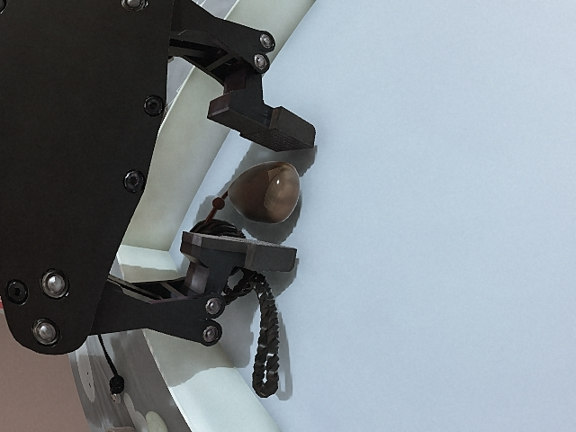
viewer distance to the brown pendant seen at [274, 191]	89 mm
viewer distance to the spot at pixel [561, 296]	46 mm
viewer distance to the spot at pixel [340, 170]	93 mm
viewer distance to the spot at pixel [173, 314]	62 mm
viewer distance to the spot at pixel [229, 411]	85 mm
